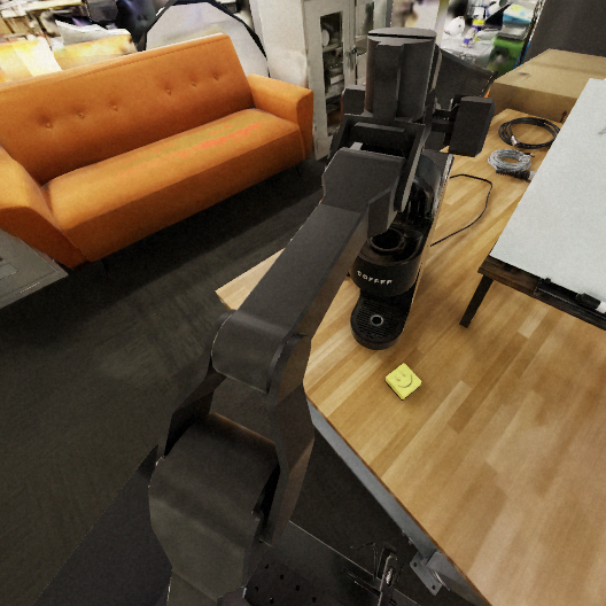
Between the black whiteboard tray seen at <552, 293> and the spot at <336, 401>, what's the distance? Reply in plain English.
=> About 16.7 inches apart.
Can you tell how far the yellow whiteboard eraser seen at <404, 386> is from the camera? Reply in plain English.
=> About 22.6 inches.
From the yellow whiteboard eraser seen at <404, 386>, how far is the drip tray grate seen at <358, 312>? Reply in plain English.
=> ~7.3 inches
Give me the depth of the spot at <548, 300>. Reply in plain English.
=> About 17.1 inches.
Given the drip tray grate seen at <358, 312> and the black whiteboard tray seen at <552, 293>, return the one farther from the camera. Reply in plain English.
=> The drip tray grate sits farther back.
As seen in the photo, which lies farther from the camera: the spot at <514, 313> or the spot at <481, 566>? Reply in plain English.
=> The more distant is the spot at <514, 313>.
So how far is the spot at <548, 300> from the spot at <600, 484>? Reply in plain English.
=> That's roughly 12.4 inches.
